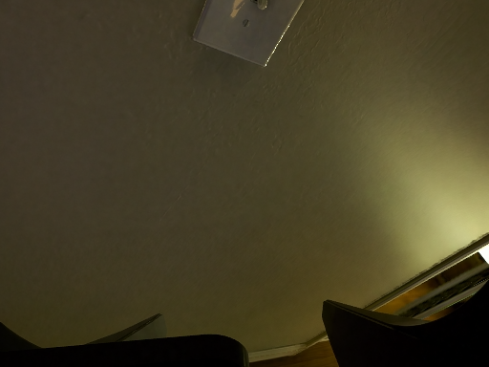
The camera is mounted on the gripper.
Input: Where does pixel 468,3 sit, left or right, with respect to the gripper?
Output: Right.
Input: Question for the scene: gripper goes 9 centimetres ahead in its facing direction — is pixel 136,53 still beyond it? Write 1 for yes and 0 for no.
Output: 1
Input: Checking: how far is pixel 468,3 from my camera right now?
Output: 34.4 centimetres.
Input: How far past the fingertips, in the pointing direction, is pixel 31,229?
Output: 26.8 centimetres.
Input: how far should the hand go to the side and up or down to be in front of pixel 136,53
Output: Left: 8.1 centimetres, then up: 8.5 centimetres.
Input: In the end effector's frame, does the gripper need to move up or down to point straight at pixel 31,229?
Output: Down.
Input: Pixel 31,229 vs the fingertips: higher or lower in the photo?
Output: Higher.
